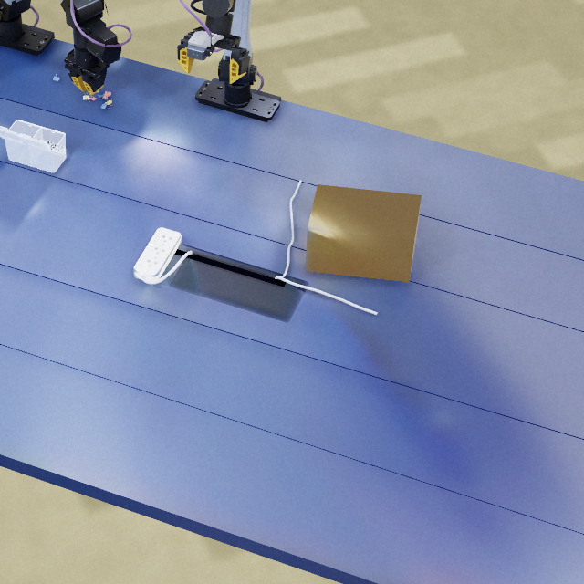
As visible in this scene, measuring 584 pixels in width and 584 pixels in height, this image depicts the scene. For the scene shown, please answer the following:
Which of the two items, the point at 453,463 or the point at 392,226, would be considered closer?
the point at 453,463

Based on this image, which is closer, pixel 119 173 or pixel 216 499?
pixel 216 499

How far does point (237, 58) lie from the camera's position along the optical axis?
10.843ft

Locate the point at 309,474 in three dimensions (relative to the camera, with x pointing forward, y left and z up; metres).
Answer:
(3.021, -0.035, -0.353)

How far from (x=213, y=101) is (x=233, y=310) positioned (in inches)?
26.31

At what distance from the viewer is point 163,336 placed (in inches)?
128.14

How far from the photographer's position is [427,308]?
10.934ft

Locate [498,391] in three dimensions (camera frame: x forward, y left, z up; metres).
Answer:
(3.181, -0.422, -0.202)

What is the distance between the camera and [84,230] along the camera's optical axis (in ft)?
11.363

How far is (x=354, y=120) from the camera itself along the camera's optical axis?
12.304ft

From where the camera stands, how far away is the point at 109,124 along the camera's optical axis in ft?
12.180

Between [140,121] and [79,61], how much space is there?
0.205 meters

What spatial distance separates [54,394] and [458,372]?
0.827 m

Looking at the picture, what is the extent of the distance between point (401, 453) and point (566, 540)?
0.361 meters

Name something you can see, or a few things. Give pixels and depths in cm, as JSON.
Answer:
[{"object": "white power strip", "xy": [157, 254], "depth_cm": 338.7}, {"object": "brown cardboard box", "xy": [341, 222], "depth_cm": 331.9}]

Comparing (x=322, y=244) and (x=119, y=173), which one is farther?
(x=119, y=173)

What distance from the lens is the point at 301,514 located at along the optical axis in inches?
116.37

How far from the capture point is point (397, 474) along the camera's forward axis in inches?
119.16
